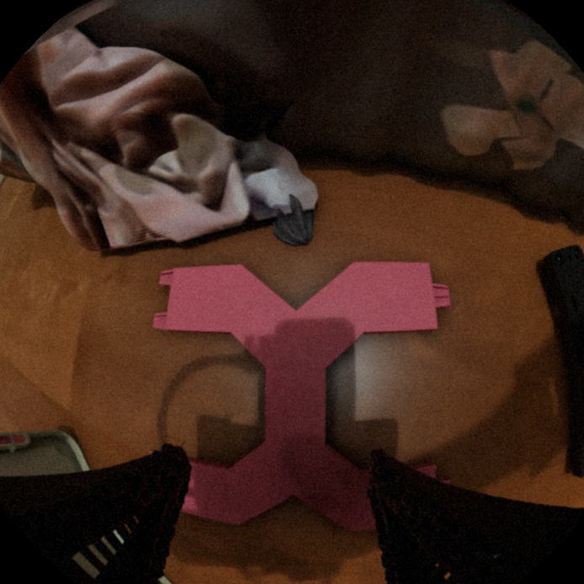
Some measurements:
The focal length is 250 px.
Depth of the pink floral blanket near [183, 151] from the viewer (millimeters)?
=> 125 mm
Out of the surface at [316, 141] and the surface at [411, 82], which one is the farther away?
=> The surface at [316, 141]
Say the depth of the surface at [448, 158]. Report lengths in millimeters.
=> 136 mm
